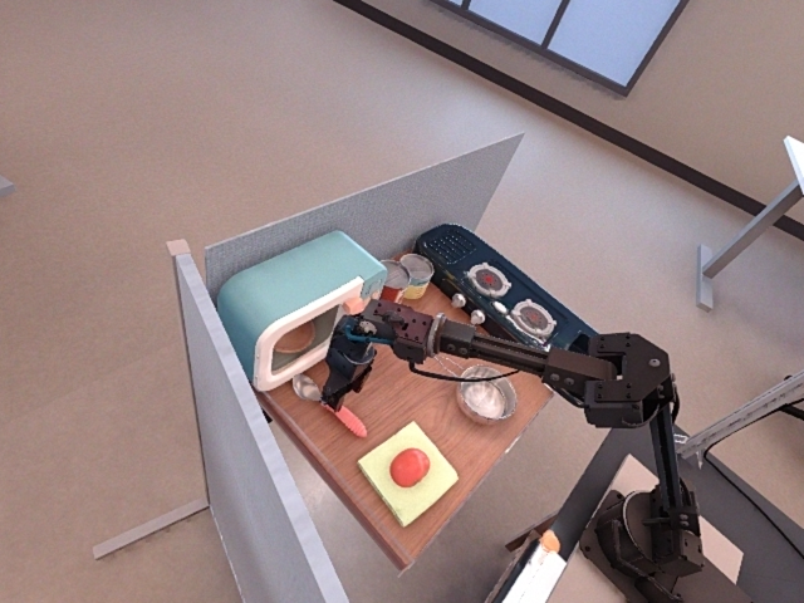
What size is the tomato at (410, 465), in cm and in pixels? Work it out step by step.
Physical size ≈ 5.4 cm
Edge pixels: (395, 482), (424, 452)
Size in the image = √((424 - 395)² + (482 - 452)²) = 42 px
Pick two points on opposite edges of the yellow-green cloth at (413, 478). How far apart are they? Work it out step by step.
Physical size ≈ 10.2 cm
Edge pixels: (385, 441), (432, 503)
Size in the image = √((432 - 385)² + (503 - 441)²) = 78 px
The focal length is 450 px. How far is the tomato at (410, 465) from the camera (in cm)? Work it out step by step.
Depth = focal length · physical size / size in the image = 450 · 5.4 / 42 = 57.9 cm
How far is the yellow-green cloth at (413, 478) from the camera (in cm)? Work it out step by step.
Depth = focal length · physical size / size in the image = 450 · 10.2 / 78 = 58.8 cm
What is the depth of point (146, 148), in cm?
202.7
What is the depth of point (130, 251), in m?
1.636
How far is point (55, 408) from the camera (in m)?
1.229
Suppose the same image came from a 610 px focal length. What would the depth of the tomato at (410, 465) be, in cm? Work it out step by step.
Depth = focal length · physical size / size in the image = 610 · 5.4 / 42 = 78.4 cm
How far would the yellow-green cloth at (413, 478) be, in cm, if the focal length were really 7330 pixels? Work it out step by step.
Depth = focal length · physical size / size in the image = 7330 · 10.2 / 78 = 958.5 cm
